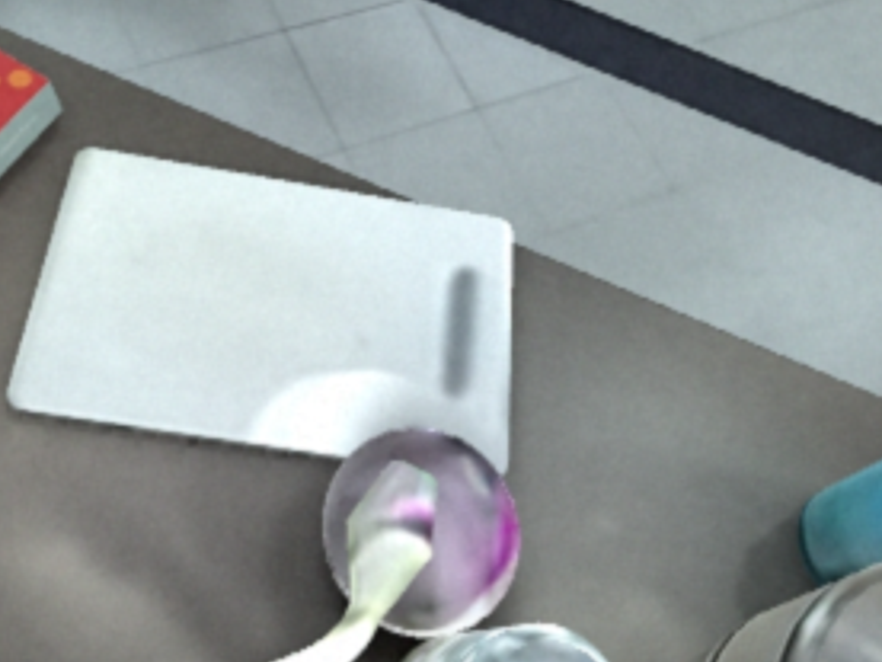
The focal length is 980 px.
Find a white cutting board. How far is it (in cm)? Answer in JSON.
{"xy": [218, 353], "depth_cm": 82.5}
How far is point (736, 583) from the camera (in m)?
0.816
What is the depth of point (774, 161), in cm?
205.4
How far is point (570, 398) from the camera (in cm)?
87.2
